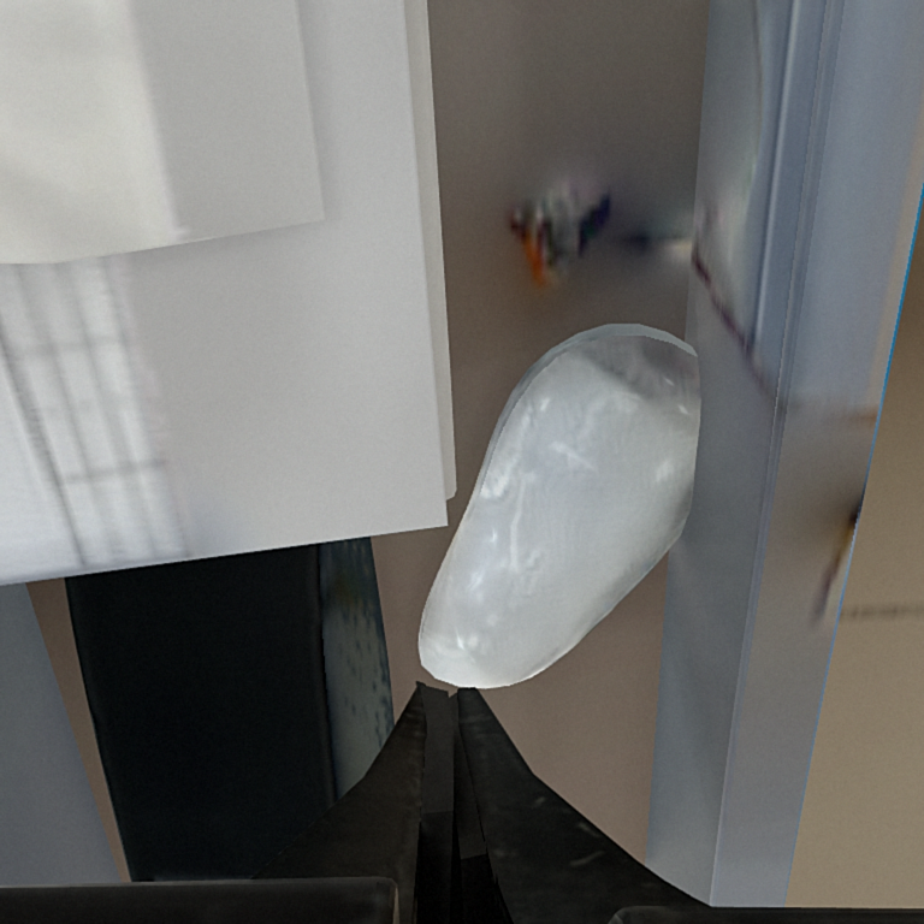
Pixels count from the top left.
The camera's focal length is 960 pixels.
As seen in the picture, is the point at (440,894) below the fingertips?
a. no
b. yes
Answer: b.
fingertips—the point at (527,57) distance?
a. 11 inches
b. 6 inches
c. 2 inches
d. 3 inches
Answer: d.
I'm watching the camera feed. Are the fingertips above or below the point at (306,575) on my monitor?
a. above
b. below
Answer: b.
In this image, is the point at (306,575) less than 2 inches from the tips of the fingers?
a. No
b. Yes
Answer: b.
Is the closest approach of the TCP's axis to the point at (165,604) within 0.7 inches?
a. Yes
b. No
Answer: b.
